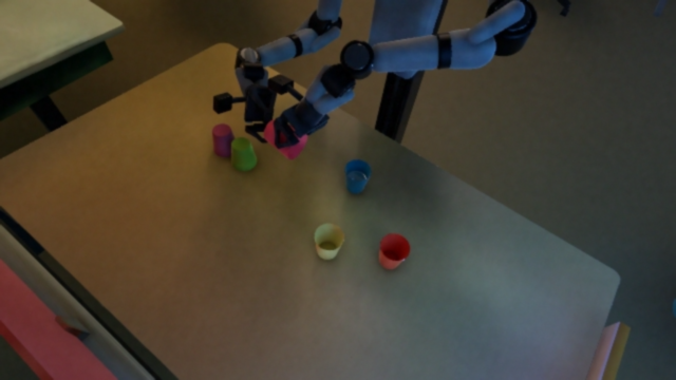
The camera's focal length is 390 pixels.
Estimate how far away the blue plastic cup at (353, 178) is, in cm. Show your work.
Real span ≈ 9.5 cm
Edge pixels: (348, 189), (363, 160)
Span in the image = √((363 - 348)² + (189 - 160)²) = 33 px
Distance from the camera = focal length × real span / span in the image = 390 × 9.5 / 33 = 112.3 cm
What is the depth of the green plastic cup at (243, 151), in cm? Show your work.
Real span ≈ 10.0 cm
Edge pixels: (243, 137), (243, 170)
Span in the image = 170 - 137 = 33 px
Distance from the camera = focal length × real span / span in the image = 390 × 10.0 / 33 = 118.2 cm
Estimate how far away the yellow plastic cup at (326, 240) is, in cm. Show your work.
Real span ≈ 9.3 cm
Edge pixels: (319, 256), (335, 225)
Span in the image = √((335 - 319)² + (256 - 225)²) = 35 px
Distance from the camera = focal length × real span / span in the image = 390 × 9.3 / 35 = 103.6 cm
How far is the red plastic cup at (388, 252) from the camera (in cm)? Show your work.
Real span ≈ 8.8 cm
Edge pixels: (380, 261), (404, 237)
Span in the image = √((404 - 380)² + (261 - 237)²) = 34 px
Distance from the camera = focal length × real span / span in the image = 390 × 8.8 / 34 = 100.9 cm
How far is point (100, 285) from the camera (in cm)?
94.5
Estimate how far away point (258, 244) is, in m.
1.038
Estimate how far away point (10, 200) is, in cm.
105.2
